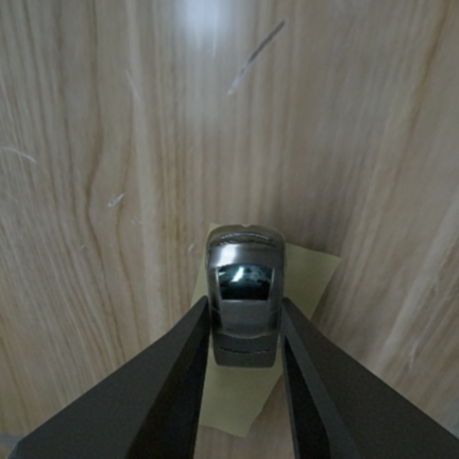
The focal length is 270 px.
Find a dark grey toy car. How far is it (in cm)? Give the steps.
Location: (232, 255)
Opposite edges: (208, 296), (283, 296)
Size in the image = 283 − 208 = 75 px
Physical size ≈ 2.8 cm
Depth = focal length × physical size ÷ size in the image = 270 × 2.8 ÷ 75 = 10.1 cm
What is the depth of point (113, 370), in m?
0.231
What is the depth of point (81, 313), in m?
0.205
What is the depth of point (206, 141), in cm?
14.3
